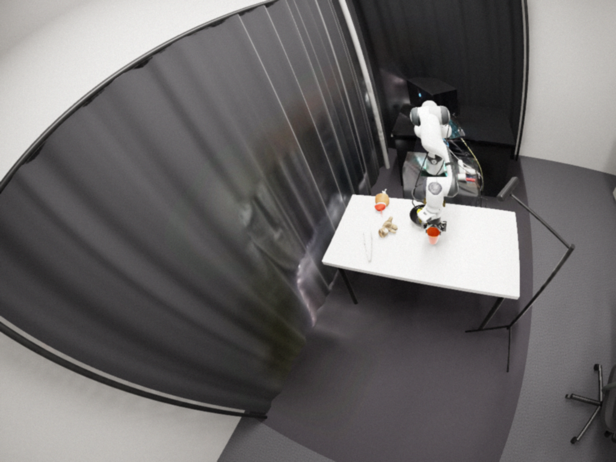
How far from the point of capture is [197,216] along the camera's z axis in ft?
3.60

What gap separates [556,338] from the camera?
50.96 inches

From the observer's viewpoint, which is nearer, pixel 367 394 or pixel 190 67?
pixel 190 67

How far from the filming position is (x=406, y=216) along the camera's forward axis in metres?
1.66

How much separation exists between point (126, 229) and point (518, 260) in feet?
6.23

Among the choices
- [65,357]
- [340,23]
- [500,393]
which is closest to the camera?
[65,357]

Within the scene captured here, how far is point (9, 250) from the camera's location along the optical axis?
0.44 metres

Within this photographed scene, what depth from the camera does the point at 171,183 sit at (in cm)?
95.7

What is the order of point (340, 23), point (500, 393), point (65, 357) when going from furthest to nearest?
point (340, 23) > point (500, 393) > point (65, 357)

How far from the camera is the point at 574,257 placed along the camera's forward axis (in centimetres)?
156.0

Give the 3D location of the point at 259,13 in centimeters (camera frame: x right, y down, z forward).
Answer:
(-26.8, -120.3, 110.6)

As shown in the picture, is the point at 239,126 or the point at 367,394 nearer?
the point at 239,126

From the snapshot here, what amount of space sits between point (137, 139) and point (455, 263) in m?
1.63

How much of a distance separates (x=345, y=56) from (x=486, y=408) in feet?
9.90

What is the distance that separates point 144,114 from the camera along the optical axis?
0.77 meters

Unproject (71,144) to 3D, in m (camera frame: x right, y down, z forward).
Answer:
(-0.752, -0.274, 0.573)

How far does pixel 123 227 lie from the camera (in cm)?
80.1

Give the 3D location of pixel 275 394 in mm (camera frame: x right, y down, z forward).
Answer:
(-258, 1314, 1839)

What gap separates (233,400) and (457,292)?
1868mm

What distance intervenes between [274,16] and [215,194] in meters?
1.15

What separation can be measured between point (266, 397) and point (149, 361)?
1.16m

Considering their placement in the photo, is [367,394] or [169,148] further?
[367,394]

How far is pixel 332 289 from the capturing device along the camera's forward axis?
2.35 metres
